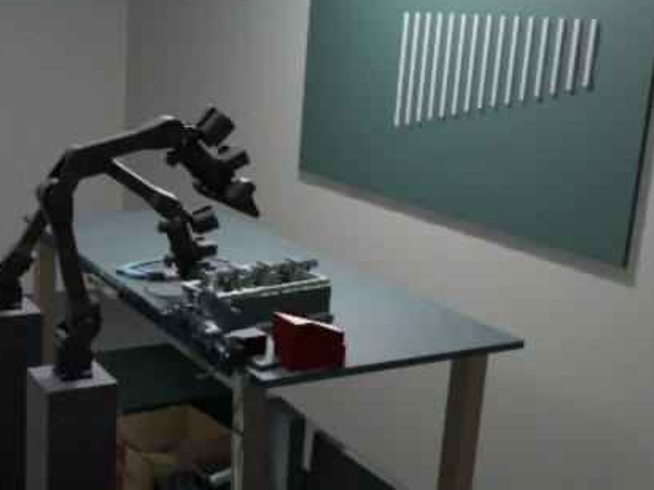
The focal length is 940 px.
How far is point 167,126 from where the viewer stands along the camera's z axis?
1831 mm

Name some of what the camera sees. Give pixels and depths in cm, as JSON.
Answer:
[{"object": "grey engine component", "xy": [190, 325], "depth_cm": 212.7}]

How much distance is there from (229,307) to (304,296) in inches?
9.15

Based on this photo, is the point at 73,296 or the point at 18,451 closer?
the point at 73,296

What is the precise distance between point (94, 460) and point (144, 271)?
883 millimetres

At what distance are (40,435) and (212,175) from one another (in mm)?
614

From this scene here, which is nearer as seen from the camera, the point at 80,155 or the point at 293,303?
the point at 80,155

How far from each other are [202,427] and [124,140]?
134.5 cm

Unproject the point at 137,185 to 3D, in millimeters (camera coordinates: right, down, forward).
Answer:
(-463, -146, 2307)

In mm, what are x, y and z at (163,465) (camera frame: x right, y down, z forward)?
(-463, 622, 2655)

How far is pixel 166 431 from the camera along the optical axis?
9.657ft

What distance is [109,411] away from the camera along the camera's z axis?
6.149ft

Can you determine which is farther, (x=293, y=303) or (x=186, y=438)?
(x=186, y=438)

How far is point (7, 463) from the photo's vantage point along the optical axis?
2.312 meters

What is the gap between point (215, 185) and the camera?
191.7 cm

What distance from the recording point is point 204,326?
2.099 metres

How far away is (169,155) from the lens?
1.865 metres

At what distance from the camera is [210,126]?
6.169 feet
